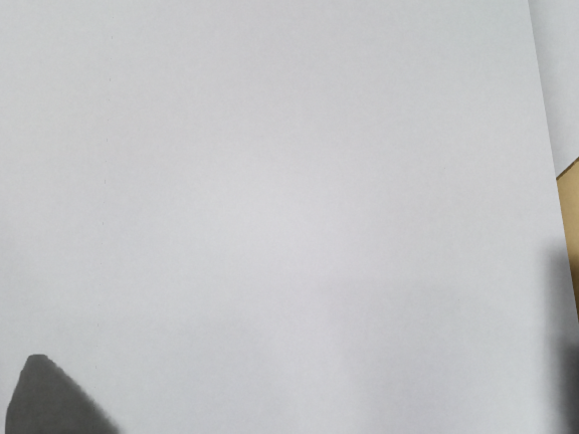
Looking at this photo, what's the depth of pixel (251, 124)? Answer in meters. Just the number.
0.102
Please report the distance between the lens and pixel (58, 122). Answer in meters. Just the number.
0.107
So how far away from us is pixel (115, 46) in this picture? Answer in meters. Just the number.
0.110
